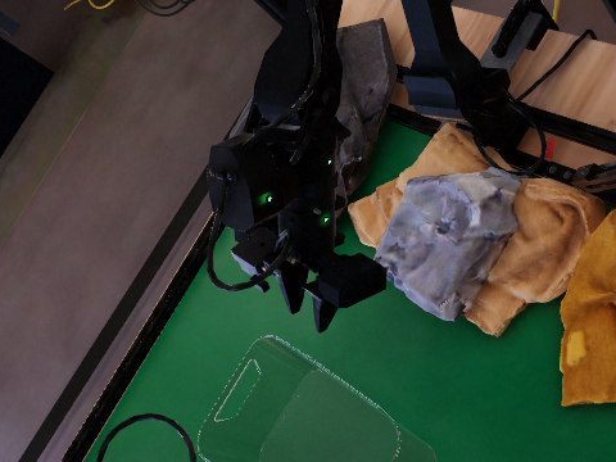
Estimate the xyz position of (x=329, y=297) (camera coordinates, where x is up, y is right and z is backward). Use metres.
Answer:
(-0.062, 0.020, -0.848)

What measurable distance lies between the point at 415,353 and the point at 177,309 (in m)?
0.422

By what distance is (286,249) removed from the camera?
2.424 ft

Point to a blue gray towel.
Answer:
[478,226]

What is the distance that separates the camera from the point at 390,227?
1.068 metres

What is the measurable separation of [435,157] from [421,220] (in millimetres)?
87

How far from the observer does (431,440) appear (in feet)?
3.324

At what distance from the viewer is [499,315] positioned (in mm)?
1003

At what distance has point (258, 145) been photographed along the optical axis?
0.789m

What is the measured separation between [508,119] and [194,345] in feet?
1.801

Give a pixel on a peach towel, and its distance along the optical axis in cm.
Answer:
(524, 268), 99.5 cm

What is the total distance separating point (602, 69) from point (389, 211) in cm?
30.7

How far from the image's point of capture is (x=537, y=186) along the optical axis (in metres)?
1.002

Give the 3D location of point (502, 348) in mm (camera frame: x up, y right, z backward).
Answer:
(-132, 218, -1007)

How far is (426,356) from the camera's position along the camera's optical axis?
1060mm

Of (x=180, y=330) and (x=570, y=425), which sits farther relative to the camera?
(x=180, y=330)

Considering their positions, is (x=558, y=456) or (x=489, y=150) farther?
(x=489, y=150)

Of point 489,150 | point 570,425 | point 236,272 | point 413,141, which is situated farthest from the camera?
point 236,272

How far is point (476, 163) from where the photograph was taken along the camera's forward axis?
3.451ft
